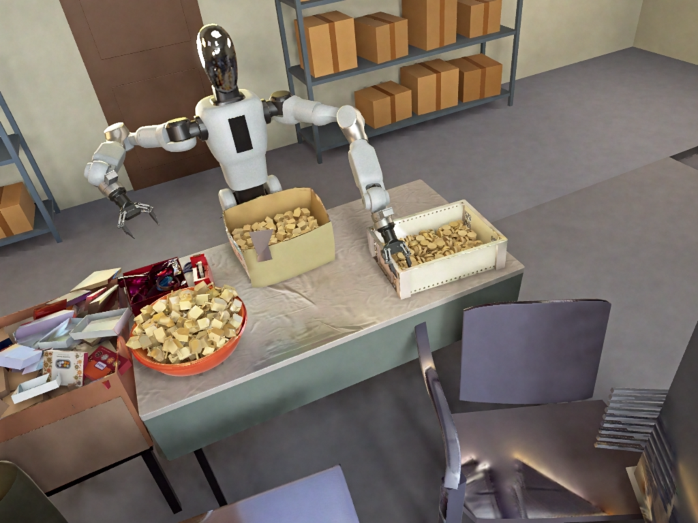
Find the depth of the white plastic crate located at (466, 262). Give it in m.
2.04 m
If you stretched a string from the carton located at (312, 248) straight to the white plastic crate located at (466, 262), how long would it be? Give it in m.
0.60 m
Between point (458, 297) and point (133, 492), which is at greater depth?
Point (133, 492)
How far off is the carton located at (312, 248) from whoever took this picture? Give it in m.
2.14 m
Is point (275, 306) more in the foreground than point (610, 373)? Answer yes or no.
Yes
At what distance from the camera does point (491, 353) appear? Give it in m.
1.90 m
